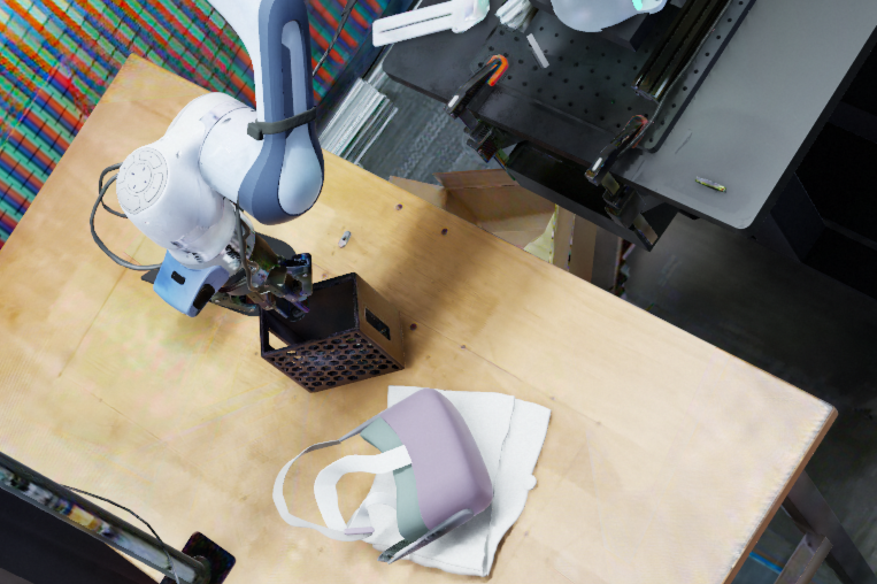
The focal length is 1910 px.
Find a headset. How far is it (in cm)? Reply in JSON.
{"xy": [445, 476], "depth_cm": 218.1}
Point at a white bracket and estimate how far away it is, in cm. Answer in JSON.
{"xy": [458, 16], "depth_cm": 255.3}
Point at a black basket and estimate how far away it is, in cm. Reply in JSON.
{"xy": [345, 296], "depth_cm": 233.2}
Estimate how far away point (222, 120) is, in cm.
201.6
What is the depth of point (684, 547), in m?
2.120
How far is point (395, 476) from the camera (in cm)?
222.0
